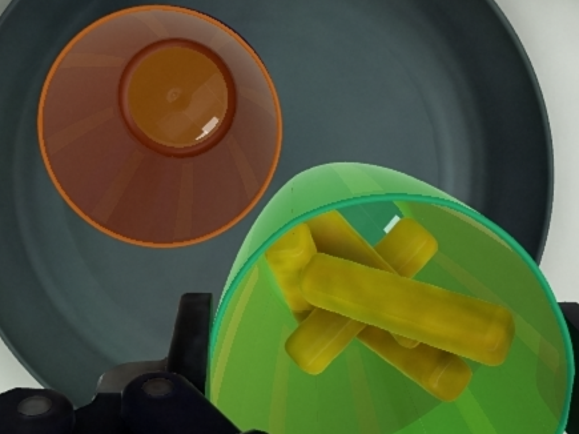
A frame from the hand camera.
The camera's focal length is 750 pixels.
Input: What's the camera depth reading for the toy chip at x=439, y=325 in millimetres? Return JSON.
Output: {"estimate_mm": 170}
Input: Report the depth value at the orange cup at x=206, y=129. [millimetres] Return JSON.
Output: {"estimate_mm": 314}
Input: From where the camera sits, does pixel x=119, y=373 lie nearer than pixel x=73, y=1? Return JSON.
Output: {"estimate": true}
Input: Distance of pixel x=250, y=213 from the lens in millimetres? Return JSON.
Output: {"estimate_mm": 347}
